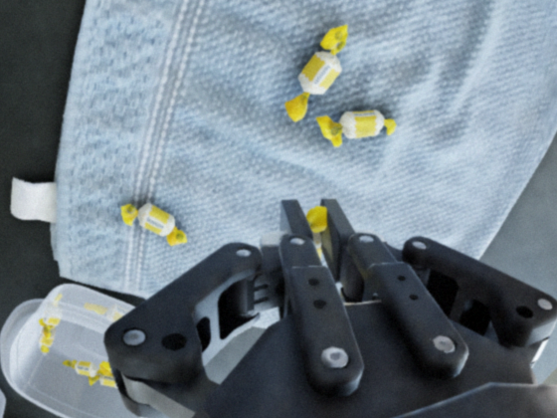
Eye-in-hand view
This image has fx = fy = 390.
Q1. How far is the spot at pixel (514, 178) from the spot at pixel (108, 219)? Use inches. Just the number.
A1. 12.0

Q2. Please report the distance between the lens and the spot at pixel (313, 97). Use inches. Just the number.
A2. 8.8

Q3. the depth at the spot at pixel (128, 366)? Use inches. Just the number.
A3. 3.1

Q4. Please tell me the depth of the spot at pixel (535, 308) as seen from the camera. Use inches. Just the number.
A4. 3.7

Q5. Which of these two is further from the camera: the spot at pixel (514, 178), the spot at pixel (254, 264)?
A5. spot at pixel (514, 178)

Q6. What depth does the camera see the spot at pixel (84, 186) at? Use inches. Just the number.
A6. 9.2

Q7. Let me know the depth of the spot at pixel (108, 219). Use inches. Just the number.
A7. 9.8

